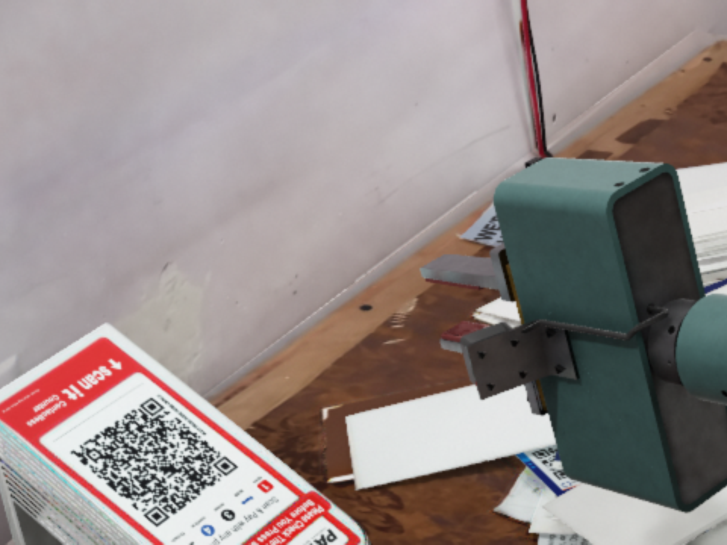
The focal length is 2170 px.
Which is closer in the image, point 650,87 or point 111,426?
point 111,426

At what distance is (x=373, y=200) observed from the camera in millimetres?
1570

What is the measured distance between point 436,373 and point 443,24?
29.4cm

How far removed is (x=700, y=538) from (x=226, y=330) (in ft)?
1.30

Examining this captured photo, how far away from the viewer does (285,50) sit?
1.46 m

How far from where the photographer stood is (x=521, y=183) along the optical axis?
0.96m

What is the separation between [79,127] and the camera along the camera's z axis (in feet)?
4.29

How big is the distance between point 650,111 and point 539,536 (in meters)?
0.60

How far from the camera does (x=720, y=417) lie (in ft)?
3.18

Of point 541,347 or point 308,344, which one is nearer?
point 541,347

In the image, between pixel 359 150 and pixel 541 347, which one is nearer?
pixel 541 347

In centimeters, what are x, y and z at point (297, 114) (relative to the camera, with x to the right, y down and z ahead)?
(-4.5, -10.8, 147.9)

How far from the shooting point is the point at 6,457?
1.20 meters

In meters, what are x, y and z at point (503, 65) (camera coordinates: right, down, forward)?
(0.108, -0.160, 1.675)

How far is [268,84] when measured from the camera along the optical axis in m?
1.45

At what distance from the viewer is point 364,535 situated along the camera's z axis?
3.928ft

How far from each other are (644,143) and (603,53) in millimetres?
110
